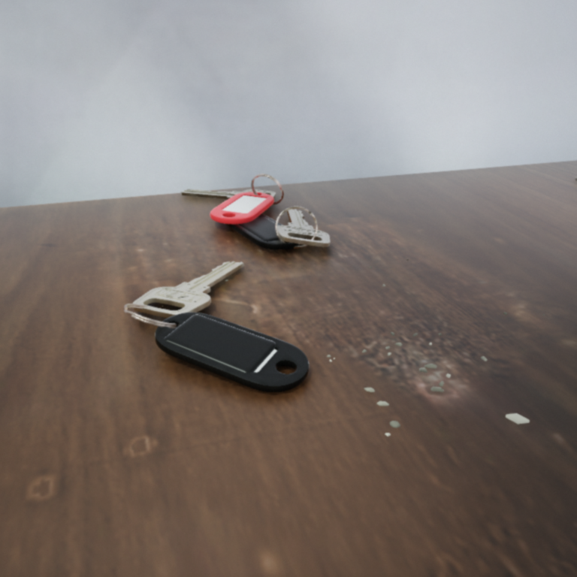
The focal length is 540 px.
Going straight from the key at pixel <239, 204> to the surface at <396, 124> covers 207 millimeters.
For the key at pixel <239, 204> versus the surface at <330, 496>, closer to the camera is the surface at <330, 496>.
As far as I can tell, the surface at <58, 124> is 347 millimeters from the camera.
Seen from the camera, the surface at <400, 496> lies at a depth of 118 millimeters.
Seen from the camera, the surface at <396, 124> lies at a depth of 425 millimeters.
The depth of the surface at <406, 67> is 407 millimeters.
Measured from the camera, the surface at <530, 285> is 211 millimeters away.
The range from the camera to the surface at <360, 267> is 222 millimeters.
